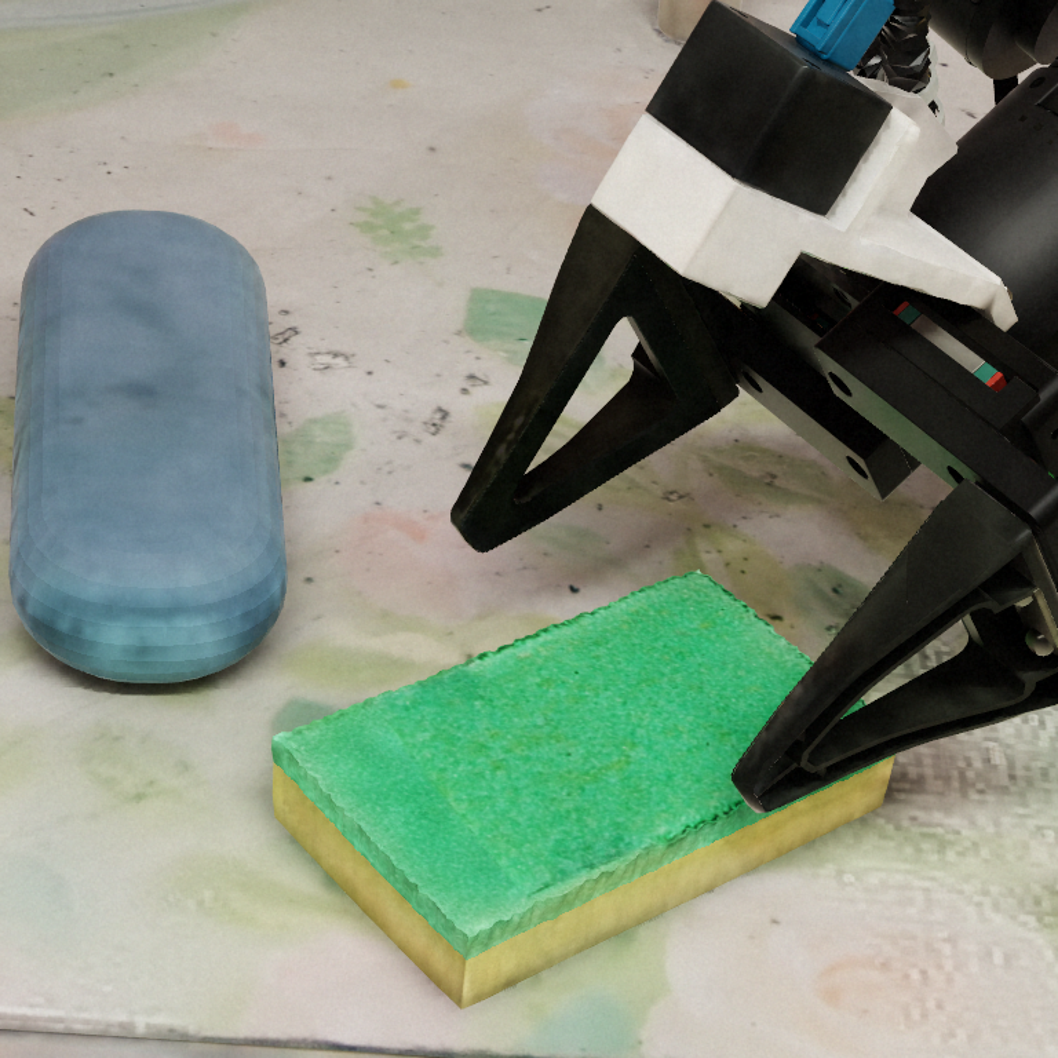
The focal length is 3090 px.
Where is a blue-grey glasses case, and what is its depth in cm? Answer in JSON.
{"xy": [159, 481], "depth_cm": 68.1}
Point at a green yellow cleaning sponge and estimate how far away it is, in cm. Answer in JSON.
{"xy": [480, 853], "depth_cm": 61.6}
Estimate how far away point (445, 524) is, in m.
0.74
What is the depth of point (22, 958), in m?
0.61
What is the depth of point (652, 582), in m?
0.73
